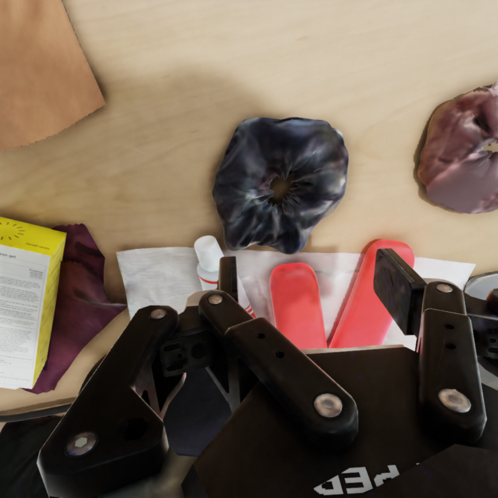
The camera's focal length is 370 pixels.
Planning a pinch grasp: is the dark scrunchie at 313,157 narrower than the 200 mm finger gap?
yes
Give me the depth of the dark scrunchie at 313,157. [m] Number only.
0.228
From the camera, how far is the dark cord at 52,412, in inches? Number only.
13.2
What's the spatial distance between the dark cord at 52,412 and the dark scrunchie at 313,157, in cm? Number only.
31.7
